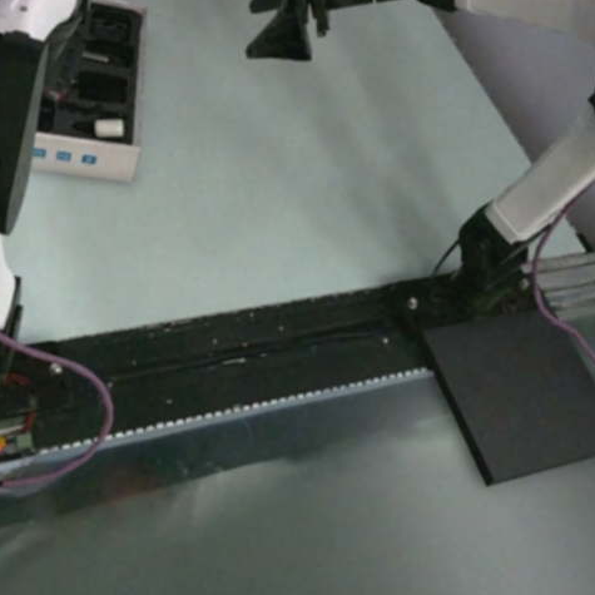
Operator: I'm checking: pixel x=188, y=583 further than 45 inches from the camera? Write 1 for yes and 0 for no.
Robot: 0
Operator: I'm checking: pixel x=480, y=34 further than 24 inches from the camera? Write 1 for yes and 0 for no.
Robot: 1
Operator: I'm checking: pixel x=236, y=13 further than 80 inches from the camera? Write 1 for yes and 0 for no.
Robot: 0
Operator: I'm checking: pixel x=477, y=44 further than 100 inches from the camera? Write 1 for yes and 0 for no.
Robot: 0
